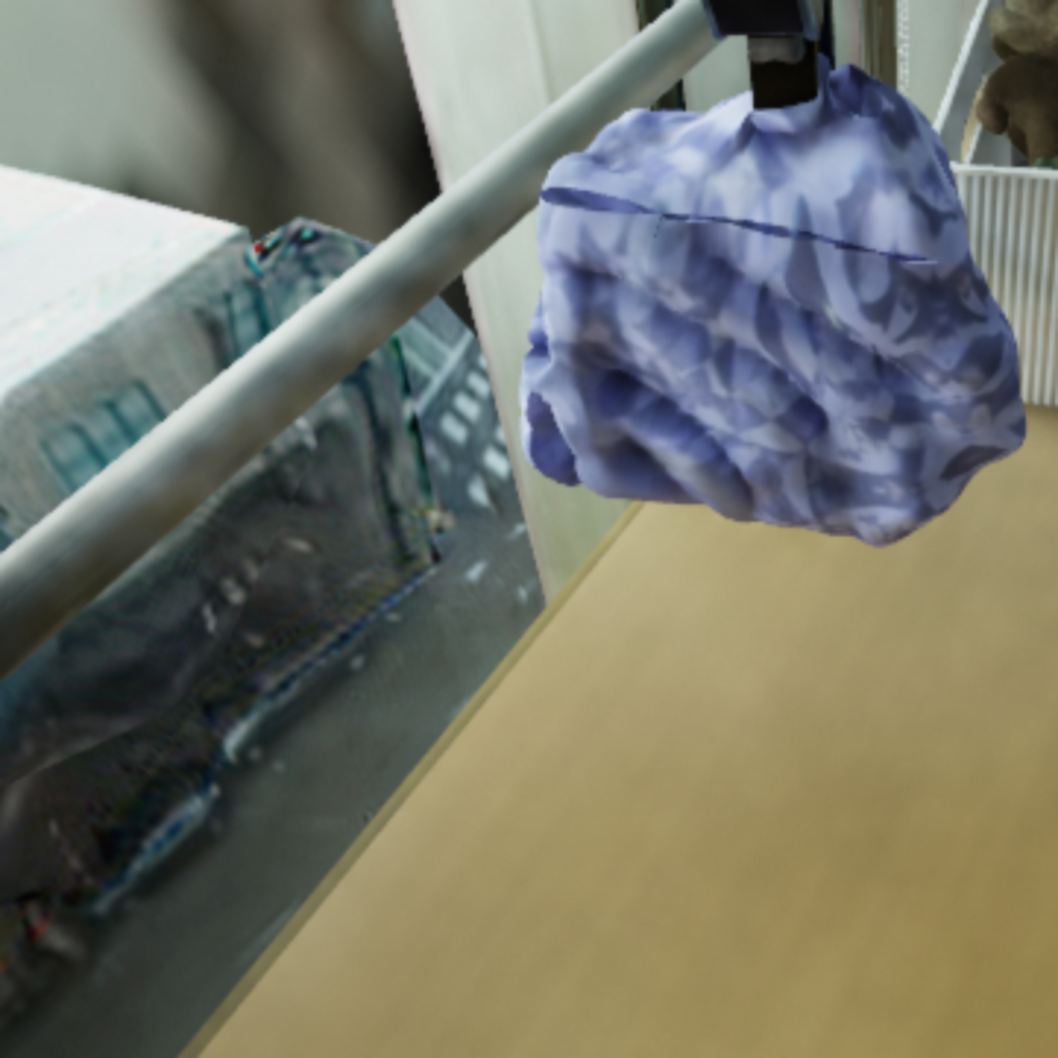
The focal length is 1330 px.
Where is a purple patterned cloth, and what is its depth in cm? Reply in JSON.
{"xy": [710, 285], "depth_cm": 45.4}
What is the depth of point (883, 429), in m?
0.452
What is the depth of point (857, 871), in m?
0.556
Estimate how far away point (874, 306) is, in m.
0.433
